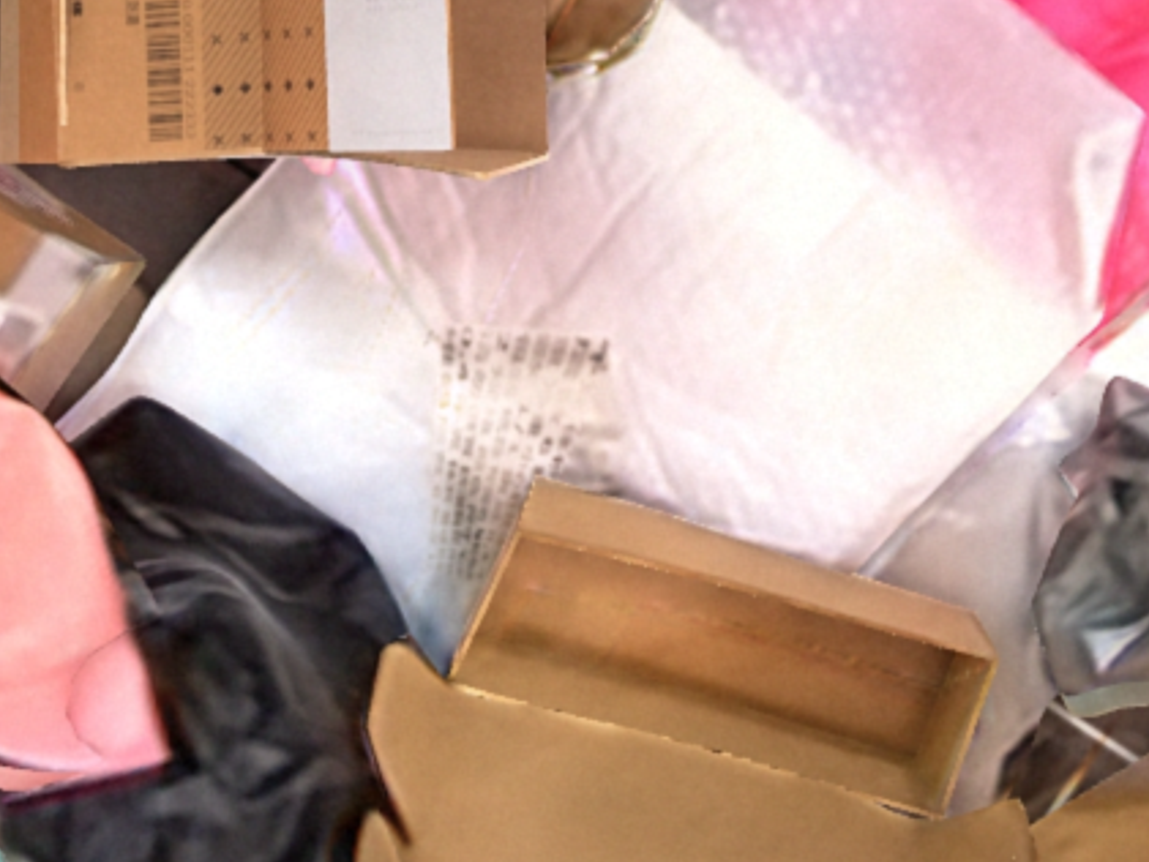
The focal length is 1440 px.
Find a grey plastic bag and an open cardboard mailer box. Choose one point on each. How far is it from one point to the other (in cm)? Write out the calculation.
Grey plastic bag: pixel (1120, 620), depth ~ 53.7 cm
Open cardboard mailer box: pixel (724, 746), depth ~ 52.6 cm
Offset in the image plane ~ 15.5 cm
Depth offset = 53.7 - 52.6 = 1.1 cm
Distance = sqrt(offset in the image plane**2 + depth offset**2) = sqrt(15.5**2 + 1.1**2) = 15.5 cm
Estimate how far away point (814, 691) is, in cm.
56.8
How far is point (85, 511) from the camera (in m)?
0.425
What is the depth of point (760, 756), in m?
0.526
